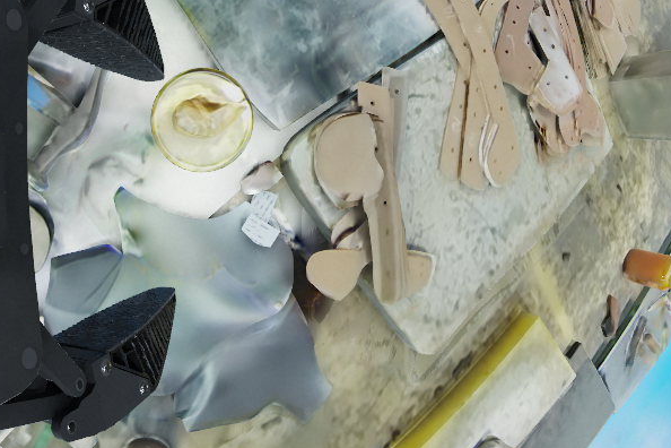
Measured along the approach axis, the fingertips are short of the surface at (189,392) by 7.2 inches.
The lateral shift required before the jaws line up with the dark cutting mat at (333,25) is 2.3 inches right.
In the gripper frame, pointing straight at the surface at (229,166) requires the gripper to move up.
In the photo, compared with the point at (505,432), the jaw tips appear higher.
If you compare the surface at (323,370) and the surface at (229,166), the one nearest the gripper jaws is the surface at (229,166).
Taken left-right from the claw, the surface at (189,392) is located 3.5 inches left.
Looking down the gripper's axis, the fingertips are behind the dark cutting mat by 8.5 inches.
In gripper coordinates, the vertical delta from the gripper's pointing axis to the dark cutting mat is 6.0 inches up.
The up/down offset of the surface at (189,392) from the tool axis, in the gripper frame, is 8.8 inches down.
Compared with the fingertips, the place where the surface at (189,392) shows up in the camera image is lower.
